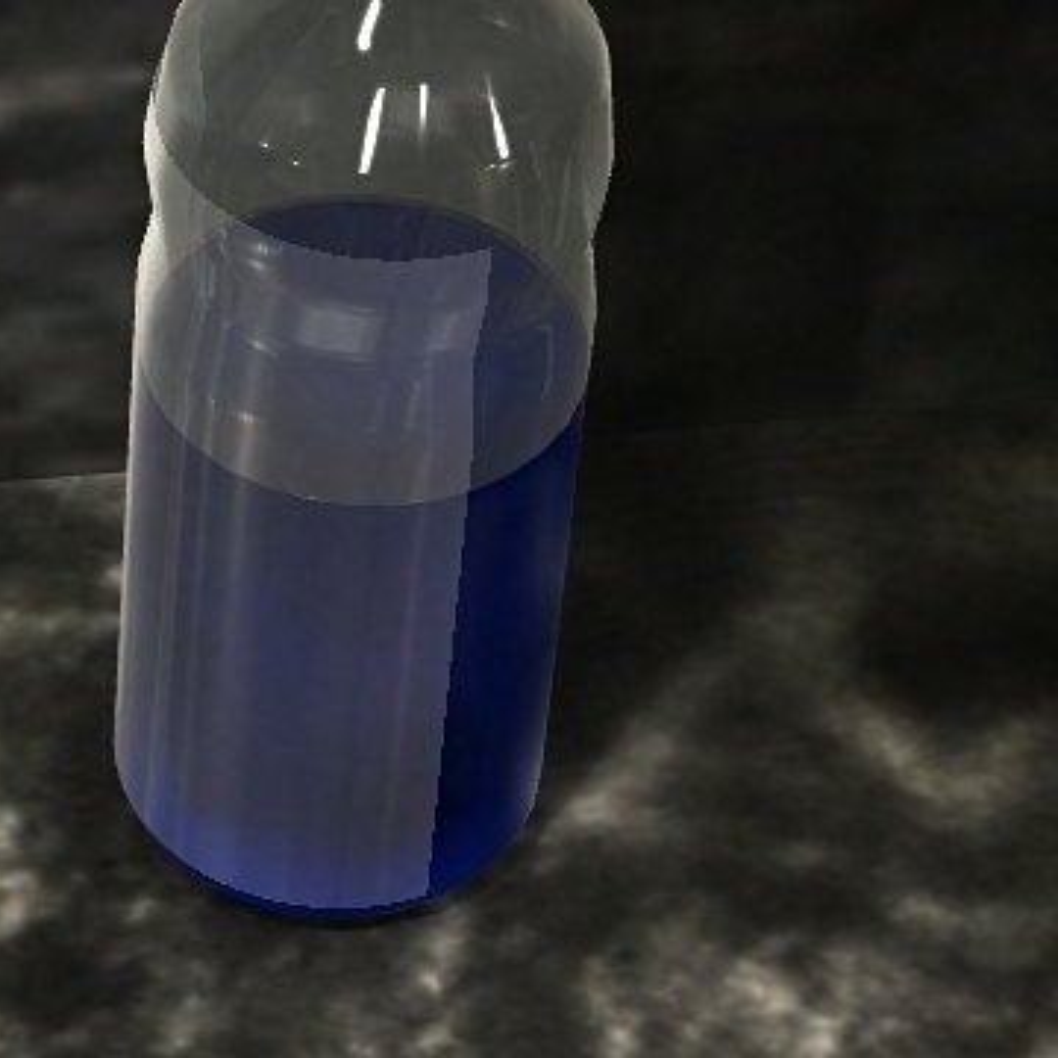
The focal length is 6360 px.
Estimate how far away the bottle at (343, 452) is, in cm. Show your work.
Physical span ≈ 6.2 cm
Opposite edges: (129, 441), (578, 465)
Apparent span = sqrt((578 - 129)^2 + (465 - 441)^2) = 450 px
Depth = focal length * physical span / apparent span = 6360 * 6.2 / 450 = 87.6 cm
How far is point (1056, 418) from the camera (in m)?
1.004
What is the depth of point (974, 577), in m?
0.978
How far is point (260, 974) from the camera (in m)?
0.918
